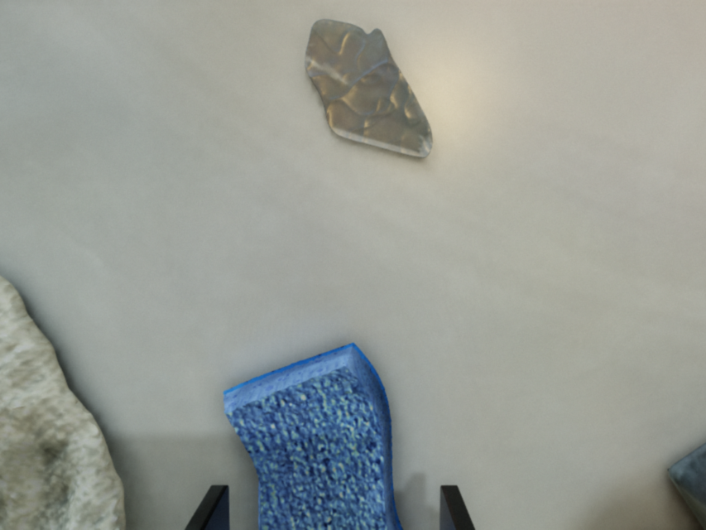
(1) Let me know the depth of the blue sponge at 294,410. Answer in a sentence.
Solution: The distance between the camera and the blue sponge at 294,410 comes out to 166 mm.
(2) Let me know the depth of pixel 130,418. Answer in a sentence.
Solution: The distance between the camera and pixel 130,418 comes out to 185 mm.
(3) Let me know the depth of pixel 140,274. Answer in a sentence.
Solution: The distance between the camera and pixel 140,274 comes out to 180 mm.
(4) Let me know the depth of pixel 306,460. Answer in a sentence.
Solution: The distance between the camera and pixel 306,460 comes out to 169 mm.
(5) Let me know the depth of pixel 607,139. Answer in a sentence.
Solution: The distance between the camera and pixel 607,139 comes out to 178 mm.
(6) Let me know the depth of pixel 569,409. Answer in a sentence.
Solution: The distance between the camera and pixel 569,409 comes out to 186 mm.
